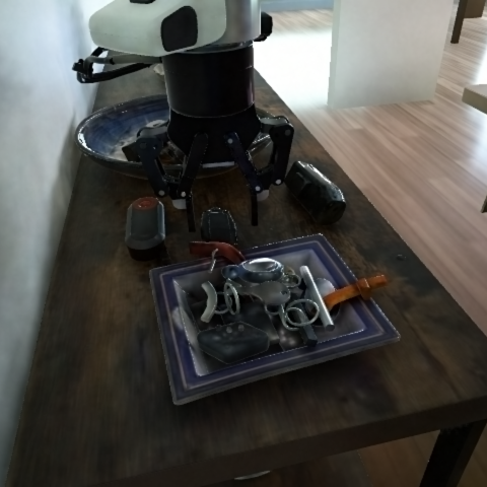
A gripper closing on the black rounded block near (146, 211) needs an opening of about 3.8 centimetres.
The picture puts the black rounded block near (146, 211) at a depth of 47.5 centimetres.
